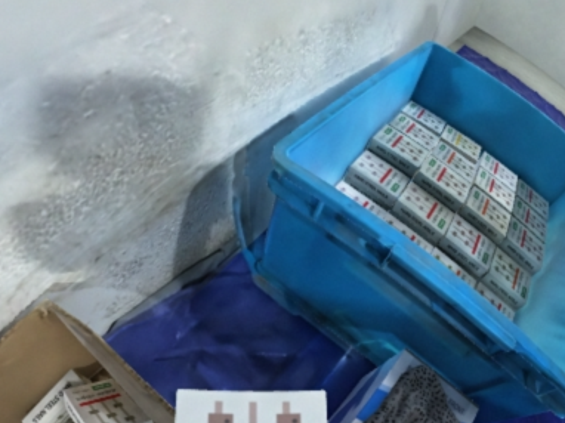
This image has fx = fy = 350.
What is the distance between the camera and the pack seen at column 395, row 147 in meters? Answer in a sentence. The pack seen at column 395, row 147 appears at a camera distance of 0.609 m.
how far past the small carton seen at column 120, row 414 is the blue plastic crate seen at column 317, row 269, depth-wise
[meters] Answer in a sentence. Seen from the camera, the blue plastic crate seen at column 317, row 269 lies further off than the small carton seen at column 120, row 414 by about 0.136 m.
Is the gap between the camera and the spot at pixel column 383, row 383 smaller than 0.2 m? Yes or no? No.
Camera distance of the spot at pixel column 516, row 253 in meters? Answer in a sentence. Measured from the camera, the spot at pixel column 516, row 253 is 0.526 m away.
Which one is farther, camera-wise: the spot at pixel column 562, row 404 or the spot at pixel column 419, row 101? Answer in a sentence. As for the spot at pixel column 562, row 404 and the spot at pixel column 419, row 101, the farther away is the spot at pixel column 419, row 101.
